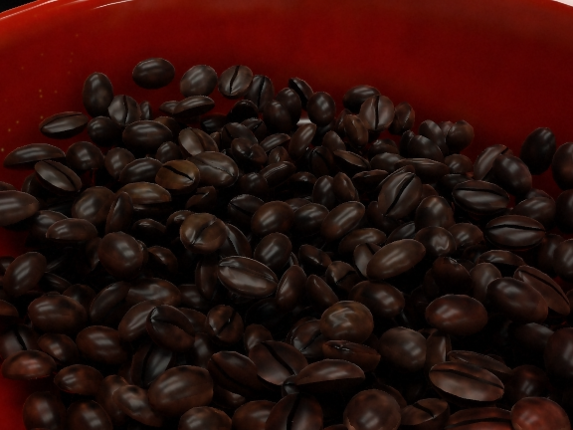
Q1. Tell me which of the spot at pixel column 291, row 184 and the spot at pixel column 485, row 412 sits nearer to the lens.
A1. The spot at pixel column 485, row 412 is in front.

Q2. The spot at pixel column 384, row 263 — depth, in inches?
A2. I'd say 4.8 inches.

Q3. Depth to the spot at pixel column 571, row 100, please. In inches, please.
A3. 5.9 inches.

